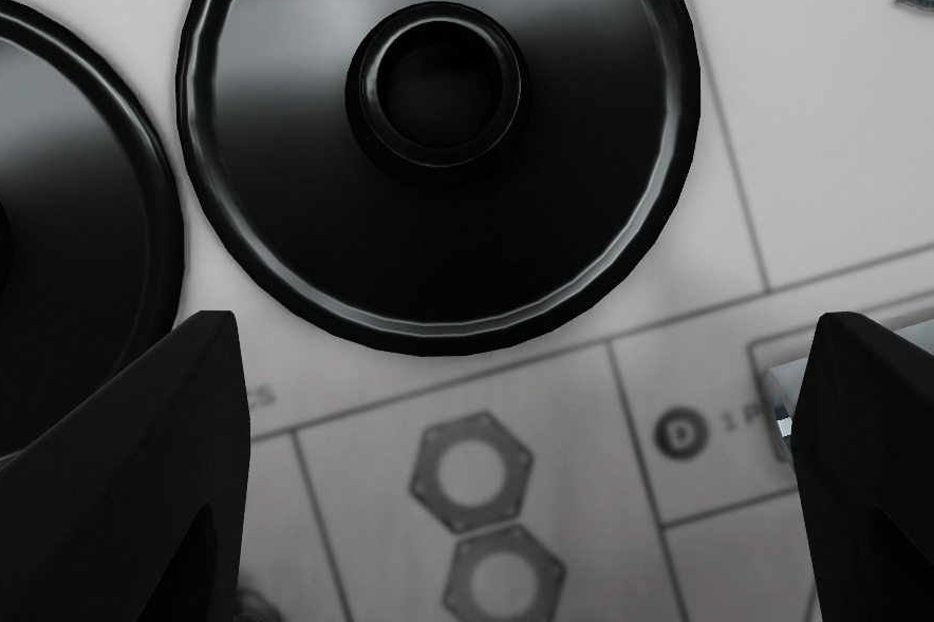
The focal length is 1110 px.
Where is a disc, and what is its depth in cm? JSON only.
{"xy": [376, 14], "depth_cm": 15.8}
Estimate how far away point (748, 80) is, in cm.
16.3
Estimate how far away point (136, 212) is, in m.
0.160
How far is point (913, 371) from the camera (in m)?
0.072
